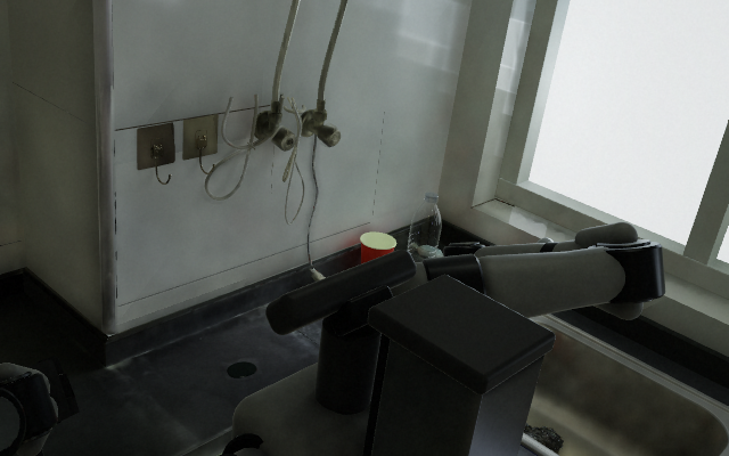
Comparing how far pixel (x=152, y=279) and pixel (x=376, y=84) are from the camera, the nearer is pixel (x=152, y=279).
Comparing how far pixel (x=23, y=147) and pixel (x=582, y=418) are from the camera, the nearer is pixel (x=23, y=147).
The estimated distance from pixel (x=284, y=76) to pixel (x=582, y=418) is 87 cm.
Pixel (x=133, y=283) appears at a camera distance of 127 cm.
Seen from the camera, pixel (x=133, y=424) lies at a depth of 116 cm.
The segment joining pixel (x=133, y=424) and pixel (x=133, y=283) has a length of 23 cm.
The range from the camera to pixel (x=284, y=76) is 133 cm.
